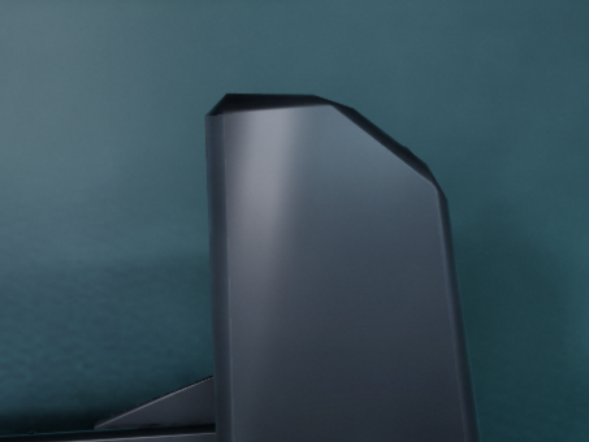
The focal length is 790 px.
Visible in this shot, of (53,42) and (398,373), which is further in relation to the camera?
(53,42)

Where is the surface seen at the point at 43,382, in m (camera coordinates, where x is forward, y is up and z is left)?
(0.127, -0.026, 0.040)

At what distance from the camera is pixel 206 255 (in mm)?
126

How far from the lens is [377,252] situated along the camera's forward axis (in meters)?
0.045

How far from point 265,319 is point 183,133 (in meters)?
0.084

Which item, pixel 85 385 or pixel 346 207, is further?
pixel 85 385

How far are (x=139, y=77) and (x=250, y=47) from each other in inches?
0.70

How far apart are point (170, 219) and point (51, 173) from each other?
0.020 metres

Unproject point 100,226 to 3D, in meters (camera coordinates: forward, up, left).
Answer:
(0.126, -0.001, 0.030)

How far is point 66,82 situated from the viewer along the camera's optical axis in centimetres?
12.5

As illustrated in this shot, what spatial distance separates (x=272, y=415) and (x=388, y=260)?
0.011 meters

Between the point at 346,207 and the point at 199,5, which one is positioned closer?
the point at 346,207

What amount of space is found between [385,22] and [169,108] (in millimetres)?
36

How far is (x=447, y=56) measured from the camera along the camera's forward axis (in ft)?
0.408

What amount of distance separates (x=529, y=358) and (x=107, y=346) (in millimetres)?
68

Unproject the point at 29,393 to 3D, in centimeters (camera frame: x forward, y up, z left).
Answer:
(12.7, -2.7, 4.2)

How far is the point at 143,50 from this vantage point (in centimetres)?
12.5

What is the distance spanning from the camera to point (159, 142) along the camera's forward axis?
12.5 cm

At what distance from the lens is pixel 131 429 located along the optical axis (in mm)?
68

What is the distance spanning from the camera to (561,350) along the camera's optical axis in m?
0.127

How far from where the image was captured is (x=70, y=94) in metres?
0.125
